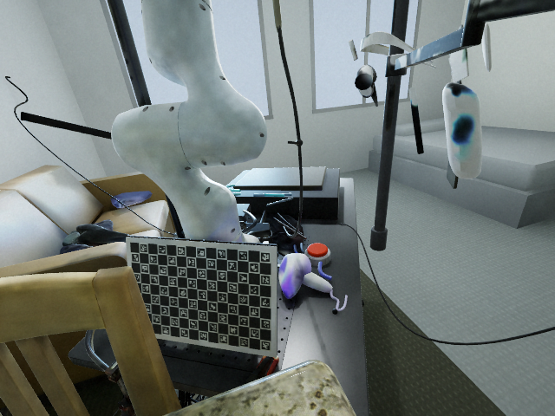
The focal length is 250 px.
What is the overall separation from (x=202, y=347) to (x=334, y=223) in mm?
573

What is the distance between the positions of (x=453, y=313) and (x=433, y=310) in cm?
9.7

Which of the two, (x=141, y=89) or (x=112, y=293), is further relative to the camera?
(x=141, y=89)

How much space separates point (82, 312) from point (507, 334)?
174.3 cm

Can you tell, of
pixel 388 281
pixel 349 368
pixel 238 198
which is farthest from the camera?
pixel 388 281

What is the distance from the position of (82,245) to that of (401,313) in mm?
1836

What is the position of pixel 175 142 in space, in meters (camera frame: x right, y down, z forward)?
(-0.155, -0.099, 0.379)

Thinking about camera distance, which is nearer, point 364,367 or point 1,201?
point 364,367

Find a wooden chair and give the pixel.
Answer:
(121,297)

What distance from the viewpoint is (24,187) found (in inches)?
54.86

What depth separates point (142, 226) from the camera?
1.68 m

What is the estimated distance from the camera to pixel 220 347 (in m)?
0.46

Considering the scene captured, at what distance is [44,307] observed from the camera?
0.26 metres

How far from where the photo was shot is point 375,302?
1.49m

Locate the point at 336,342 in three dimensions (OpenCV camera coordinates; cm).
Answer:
(11.2, 25.5, 47.1)

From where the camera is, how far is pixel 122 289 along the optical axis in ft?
0.86

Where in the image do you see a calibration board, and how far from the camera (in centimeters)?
(228, 314), 44.9 centimeters

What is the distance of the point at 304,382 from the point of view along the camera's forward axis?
21.1cm

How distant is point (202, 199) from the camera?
16.86 inches
